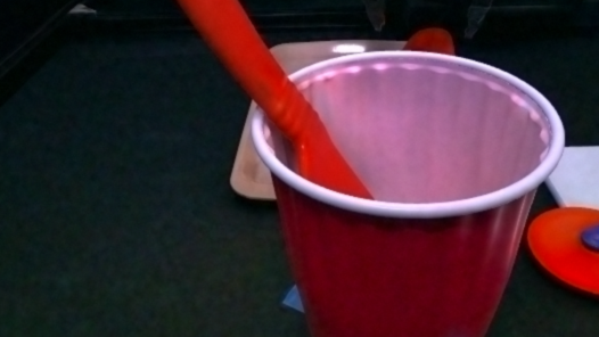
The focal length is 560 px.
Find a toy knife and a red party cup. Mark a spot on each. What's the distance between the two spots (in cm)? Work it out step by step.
Toy knife: pixel (296, 113), depth ≈ 19.6 cm
Red party cup: pixel (450, 157), depth ≈ 23.3 cm
Gap across the image ≈ 6.5 cm
Depth gap = 23.3 - 19.6 = 3.7 cm
Total distance = sqrt(gap across the image^2 + depth gap^2) = sqrt(6.5^2 + 3.7^2) = 7.5 cm
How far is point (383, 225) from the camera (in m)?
0.153
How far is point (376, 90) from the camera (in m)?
0.231
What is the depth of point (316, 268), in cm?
17.7
